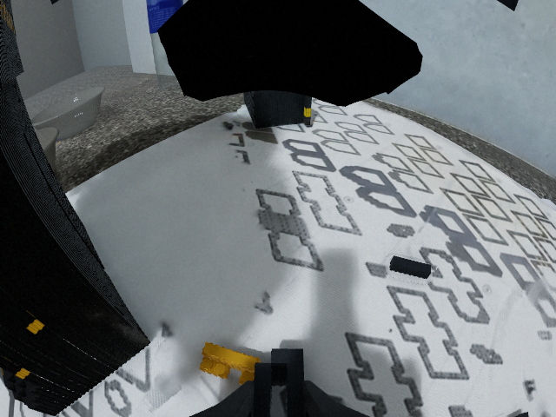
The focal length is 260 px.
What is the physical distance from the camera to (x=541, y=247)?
167mm

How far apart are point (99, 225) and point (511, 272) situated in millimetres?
358

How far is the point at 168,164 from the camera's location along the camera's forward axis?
26.6 cm

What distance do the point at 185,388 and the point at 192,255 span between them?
0.091 m

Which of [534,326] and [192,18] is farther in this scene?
[534,326]

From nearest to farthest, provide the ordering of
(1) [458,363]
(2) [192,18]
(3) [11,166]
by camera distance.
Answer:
(2) [192,18] < (3) [11,166] < (1) [458,363]

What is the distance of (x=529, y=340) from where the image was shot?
0.351 feet

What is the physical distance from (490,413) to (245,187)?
25.5cm

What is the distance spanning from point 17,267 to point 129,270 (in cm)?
11.4

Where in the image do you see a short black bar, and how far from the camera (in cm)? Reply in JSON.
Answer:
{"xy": [410, 265], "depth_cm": 15.8}

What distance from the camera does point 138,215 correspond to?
0.206m

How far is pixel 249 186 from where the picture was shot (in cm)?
23.5

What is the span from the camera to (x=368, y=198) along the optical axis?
222mm

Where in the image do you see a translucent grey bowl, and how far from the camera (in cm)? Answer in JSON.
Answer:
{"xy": [74, 118], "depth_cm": 33.1}

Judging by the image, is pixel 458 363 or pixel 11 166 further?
pixel 458 363

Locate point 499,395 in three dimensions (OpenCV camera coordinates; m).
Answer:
(0.133, 0.112, 0.087)

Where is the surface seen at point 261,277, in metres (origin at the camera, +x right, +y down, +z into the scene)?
(-0.011, 0.044, 0.164)

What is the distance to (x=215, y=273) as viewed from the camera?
0.166 m

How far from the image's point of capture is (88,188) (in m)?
0.239
